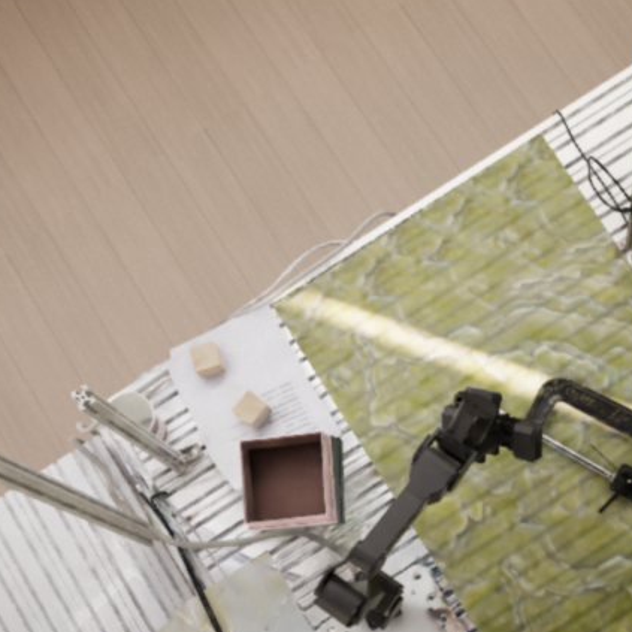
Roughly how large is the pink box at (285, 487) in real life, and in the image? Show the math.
Physical span: about 15.5 cm
Edges: (283, 434), (288, 524)
Span in pixels = sqrt((288 - 283)^2 + (524 - 434)^2) = 90 px
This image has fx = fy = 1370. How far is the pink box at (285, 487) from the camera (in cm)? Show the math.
Distance from the camera = focal length * physical span / span in pixels = 1370 * 15.5 / 90 = 235.9 cm
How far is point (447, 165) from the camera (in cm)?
343.9
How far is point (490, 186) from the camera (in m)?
2.623
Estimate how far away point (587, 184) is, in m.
2.606
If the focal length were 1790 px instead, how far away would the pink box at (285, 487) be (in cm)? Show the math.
Distance from the camera = focal length * physical span / span in pixels = 1790 * 15.5 / 90 = 308.3 cm
